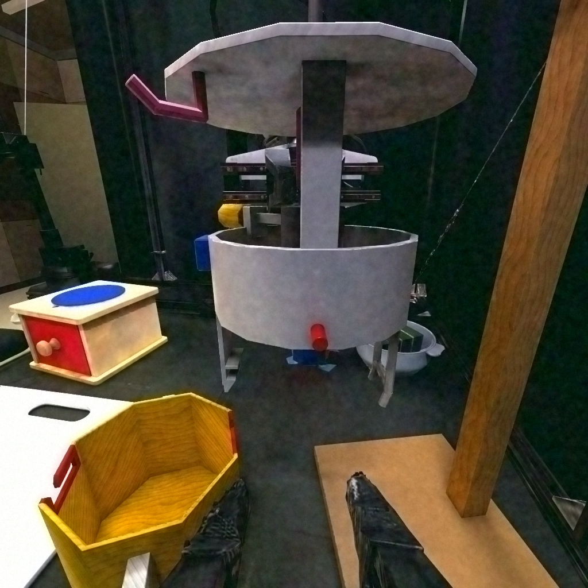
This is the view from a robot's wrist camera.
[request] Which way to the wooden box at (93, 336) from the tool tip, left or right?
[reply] Left.
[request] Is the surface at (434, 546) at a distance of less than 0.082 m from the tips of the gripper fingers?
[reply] Nope.
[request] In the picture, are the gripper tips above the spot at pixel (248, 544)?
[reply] Yep.
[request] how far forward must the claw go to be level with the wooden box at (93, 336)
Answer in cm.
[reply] 29.0 cm.
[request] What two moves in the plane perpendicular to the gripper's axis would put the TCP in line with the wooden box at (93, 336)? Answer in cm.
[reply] 29.4 cm to the left / 11.3 cm down.
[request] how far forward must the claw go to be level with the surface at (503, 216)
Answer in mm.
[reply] 330 mm.
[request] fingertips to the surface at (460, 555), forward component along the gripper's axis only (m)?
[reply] 0.048 m.
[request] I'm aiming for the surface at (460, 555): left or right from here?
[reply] Right.
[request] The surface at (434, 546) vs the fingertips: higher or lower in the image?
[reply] Lower.
